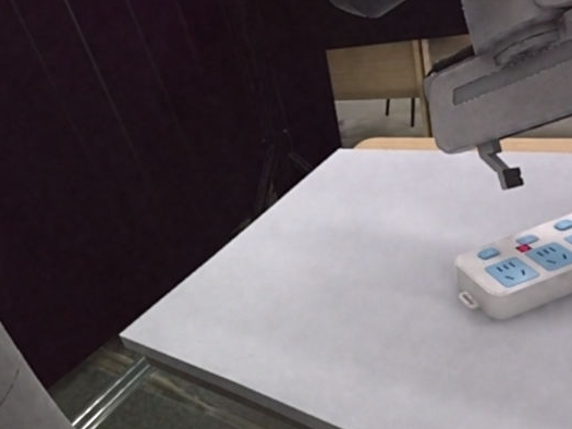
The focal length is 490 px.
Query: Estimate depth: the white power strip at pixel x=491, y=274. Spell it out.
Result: Seventeen inches
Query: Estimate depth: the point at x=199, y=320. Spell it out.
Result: Twenty-one inches
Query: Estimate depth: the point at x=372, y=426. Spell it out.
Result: Fourteen inches
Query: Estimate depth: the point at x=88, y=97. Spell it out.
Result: Fifty-seven inches
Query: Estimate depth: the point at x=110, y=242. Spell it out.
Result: Sixty inches
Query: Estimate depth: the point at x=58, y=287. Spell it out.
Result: Fifty-five inches
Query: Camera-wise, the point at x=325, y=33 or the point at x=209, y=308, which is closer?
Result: The point at x=209, y=308
